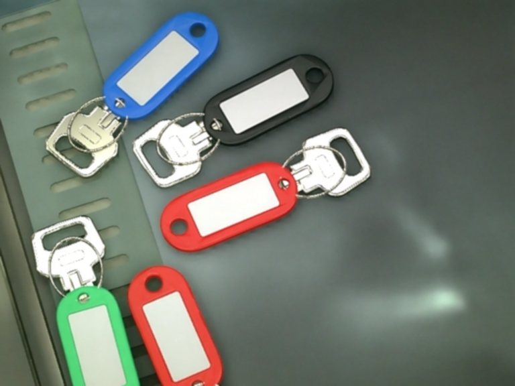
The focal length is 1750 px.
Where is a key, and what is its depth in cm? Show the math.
Location: (255, 114)
Edge pixels: (142, 166), (331, 71)
Size in pixels = sqrt((331 - 142)^2 + (166 - 71)^2) = 212 px
Actual size ≈ 7.5 cm
Depth = focal length * actual size / size in pixels = 1750 * 7.5 / 212 = 61.9 cm
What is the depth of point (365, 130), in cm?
61.4
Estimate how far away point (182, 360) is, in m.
0.58
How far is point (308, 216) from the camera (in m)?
0.60
